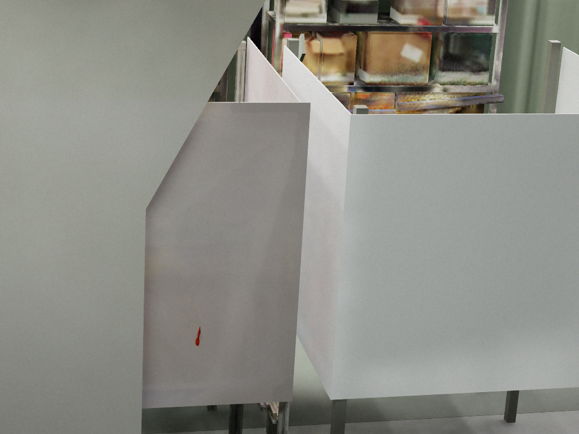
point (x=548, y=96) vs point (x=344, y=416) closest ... point (x=344, y=416)
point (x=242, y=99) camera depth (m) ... 5.27
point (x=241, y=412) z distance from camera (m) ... 5.72
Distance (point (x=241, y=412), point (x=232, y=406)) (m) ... 0.31
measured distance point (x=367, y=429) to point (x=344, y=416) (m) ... 1.26
